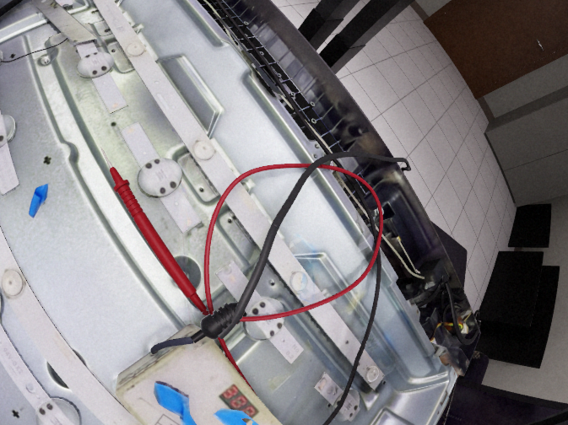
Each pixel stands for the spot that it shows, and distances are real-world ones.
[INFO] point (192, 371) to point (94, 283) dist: 2.8 in
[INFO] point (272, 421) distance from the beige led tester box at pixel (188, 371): 2.1 in
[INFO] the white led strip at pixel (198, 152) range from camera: 6.9 in
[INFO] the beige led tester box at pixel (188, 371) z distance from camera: 4.3 in
